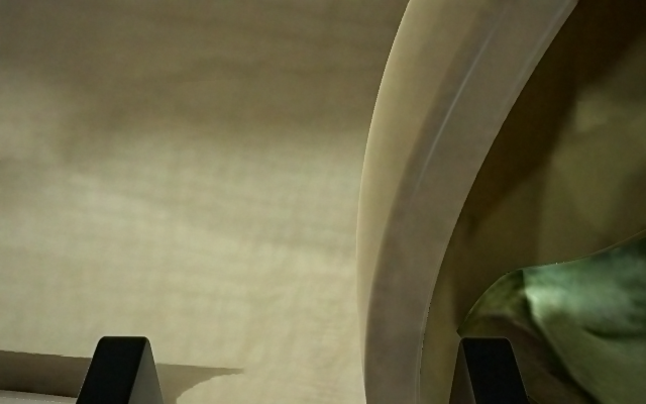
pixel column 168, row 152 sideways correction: 2.0 inches left
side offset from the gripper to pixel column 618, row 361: 3.2 inches right
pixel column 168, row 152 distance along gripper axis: 4.8 inches
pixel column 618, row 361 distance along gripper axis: 1.8 inches
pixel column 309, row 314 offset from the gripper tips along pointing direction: 5.1 inches
